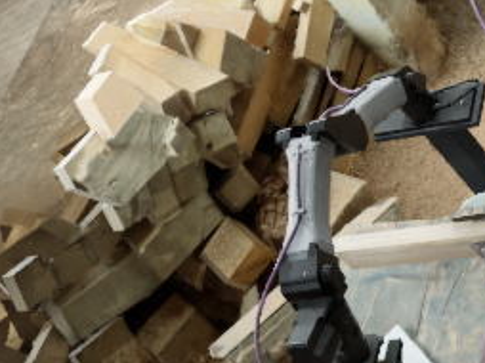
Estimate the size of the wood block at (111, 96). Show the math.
Actual size ≈ 11.1 cm
Endpoints: (88, 126), (125, 80)
Apparent size = √((125 - 88)² + (126 - 80)²) = 59 px
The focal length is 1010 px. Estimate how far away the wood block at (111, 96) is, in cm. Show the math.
Depth = focal length · actual size / apparent size = 1010 · 11.1 / 59 = 190.0 cm
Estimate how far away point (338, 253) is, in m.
1.663
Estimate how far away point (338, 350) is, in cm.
142.8
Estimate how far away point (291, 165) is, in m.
1.509
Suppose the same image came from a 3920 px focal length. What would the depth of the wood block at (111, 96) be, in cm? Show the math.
Depth = focal length · actual size / apparent size = 3920 · 11.1 / 59 = 737.5 cm
